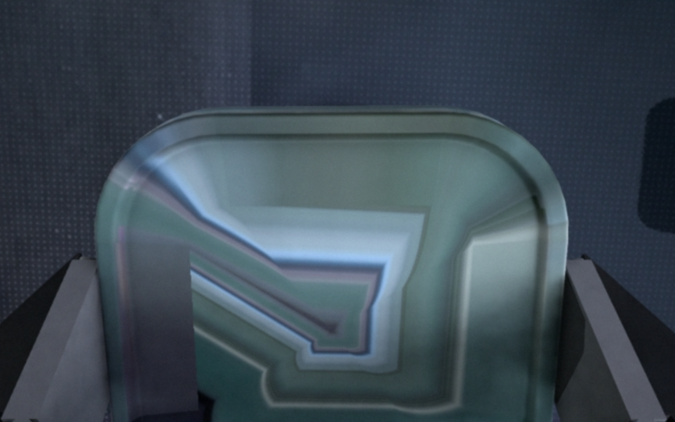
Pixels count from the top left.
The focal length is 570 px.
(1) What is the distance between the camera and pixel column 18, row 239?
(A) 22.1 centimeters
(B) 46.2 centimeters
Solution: A
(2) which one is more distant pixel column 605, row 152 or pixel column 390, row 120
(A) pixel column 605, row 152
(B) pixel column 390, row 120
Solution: A
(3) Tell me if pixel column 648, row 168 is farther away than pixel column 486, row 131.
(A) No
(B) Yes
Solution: B
